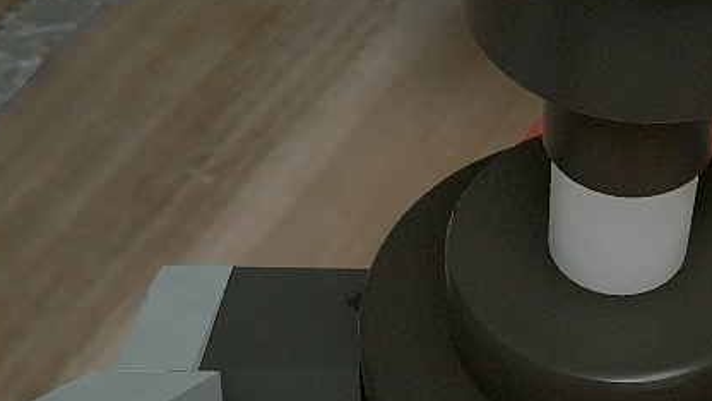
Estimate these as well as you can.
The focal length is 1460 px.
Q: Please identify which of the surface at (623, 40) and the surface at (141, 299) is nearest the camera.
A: The surface at (623, 40).
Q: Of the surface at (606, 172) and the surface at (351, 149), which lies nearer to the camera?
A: The surface at (606, 172) is closer.
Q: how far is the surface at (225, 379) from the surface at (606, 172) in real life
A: Close to 3 centimeters.
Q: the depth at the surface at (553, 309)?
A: The depth is 8 centimeters.
